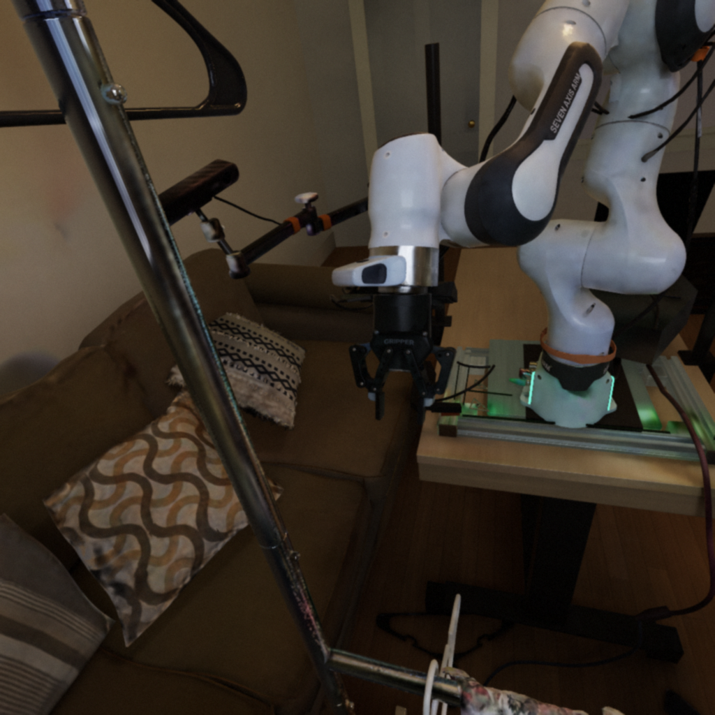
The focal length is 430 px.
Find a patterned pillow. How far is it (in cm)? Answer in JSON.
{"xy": [165, 486], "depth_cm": 104.0}
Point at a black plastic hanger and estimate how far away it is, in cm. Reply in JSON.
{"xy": [224, 63], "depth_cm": 32.6}
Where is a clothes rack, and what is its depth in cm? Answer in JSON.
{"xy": [153, 265], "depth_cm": 22.4}
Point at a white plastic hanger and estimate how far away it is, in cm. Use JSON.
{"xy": [449, 654], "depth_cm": 60.5}
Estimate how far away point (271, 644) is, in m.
0.902
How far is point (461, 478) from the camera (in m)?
0.933
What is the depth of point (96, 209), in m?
1.678
